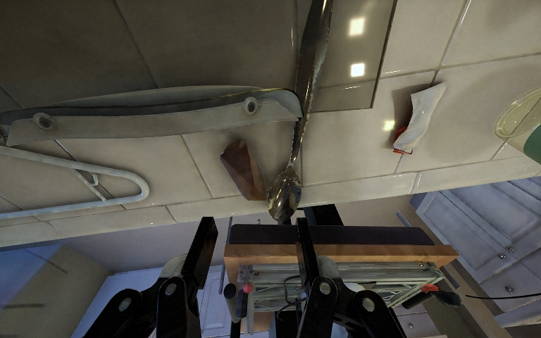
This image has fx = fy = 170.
gripper tip distance to the white plastic clothes hanger at (97, 169): 17 cm
the small brown block at (235, 158) left/right of gripper: left
the small crumpled packet at (407, 139) distance from lens: 17 cm
the small crumpled packet at (407, 139) horizontal side vs hand: right
TCP approach offset of the small brown block at (235, 158): 4 cm
